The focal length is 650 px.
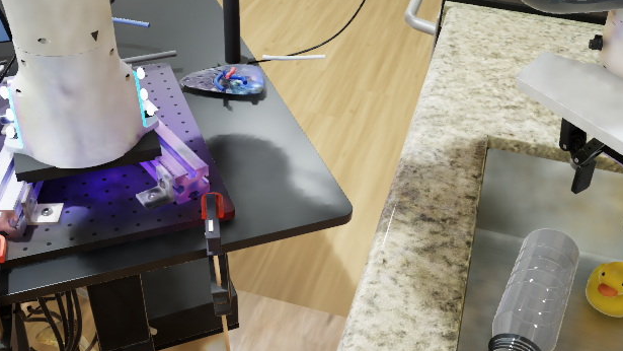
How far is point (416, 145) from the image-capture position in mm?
764

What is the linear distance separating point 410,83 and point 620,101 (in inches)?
83.64

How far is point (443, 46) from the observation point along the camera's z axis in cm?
97.5

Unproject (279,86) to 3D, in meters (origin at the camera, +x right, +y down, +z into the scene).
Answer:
(-0.126, -0.345, 2.549)

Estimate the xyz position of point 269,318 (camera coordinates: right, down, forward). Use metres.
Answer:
(-0.104, 0.357, 1.637)

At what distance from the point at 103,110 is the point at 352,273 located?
111.4 centimetres

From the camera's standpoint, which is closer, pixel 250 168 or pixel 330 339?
pixel 250 168

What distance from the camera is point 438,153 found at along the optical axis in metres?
0.753

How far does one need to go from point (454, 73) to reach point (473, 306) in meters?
0.326

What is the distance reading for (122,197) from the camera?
2.722 feet

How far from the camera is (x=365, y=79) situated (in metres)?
2.623

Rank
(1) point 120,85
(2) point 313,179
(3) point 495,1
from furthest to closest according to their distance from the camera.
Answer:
(3) point 495,1
(2) point 313,179
(1) point 120,85

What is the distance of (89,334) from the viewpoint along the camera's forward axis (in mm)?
1575

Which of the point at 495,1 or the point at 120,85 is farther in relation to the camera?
the point at 495,1

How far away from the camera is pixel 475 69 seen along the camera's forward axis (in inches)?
36.23

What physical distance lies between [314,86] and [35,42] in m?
1.893

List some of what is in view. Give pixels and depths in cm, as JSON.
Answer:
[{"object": "clear bottle", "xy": [526, 312], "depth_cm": 68.6}, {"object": "yellow rubber duck", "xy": [618, 299], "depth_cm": 75.0}]

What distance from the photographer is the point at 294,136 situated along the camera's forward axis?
977mm
